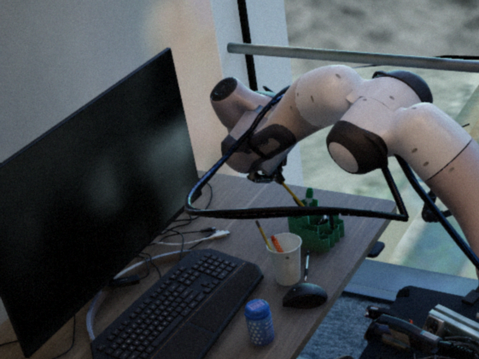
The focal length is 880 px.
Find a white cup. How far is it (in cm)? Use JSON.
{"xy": [290, 269], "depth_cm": 212.5}
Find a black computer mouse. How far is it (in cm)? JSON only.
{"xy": [306, 292], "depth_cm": 206.2}
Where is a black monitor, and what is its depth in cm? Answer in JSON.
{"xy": [132, 177], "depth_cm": 210.7}
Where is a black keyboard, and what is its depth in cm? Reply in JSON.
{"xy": [172, 340], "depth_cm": 198.8}
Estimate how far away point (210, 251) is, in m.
2.246
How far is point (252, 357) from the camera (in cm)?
195.9
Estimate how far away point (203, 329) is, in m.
2.020
